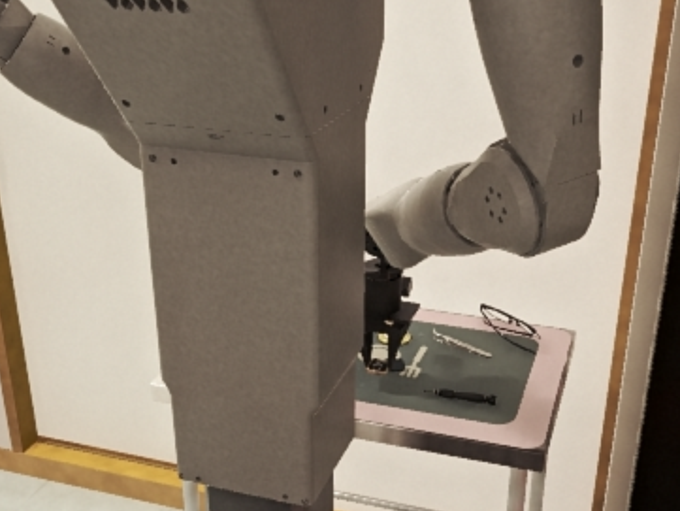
distance camera to the spot at pixel [345, 42]: 88.8 cm
front-most of the spot at pixel [208, 268], the spot at pixel [372, 329]: the spot at pixel [208, 268]
real distance the spot at pixel [345, 42] to the spot at pixel [208, 110]: 15.5 cm
the spot at pixel [567, 136] depth from viewpoint: 81.7 cm
depth of the spot at pixel [219, 506]: 106.5 cm
farther of the spot at pixel [208, 110] and the spot at pixel [475, 432]: the spot at pixel [475, 432]
distance between the spot at pixel [567, 136] and the spot at pixel [475, 432]: 58.9 cm
3D dist the spot at pixel [372, 329] to the spot at pixel [219, 506]: 38.8 cm
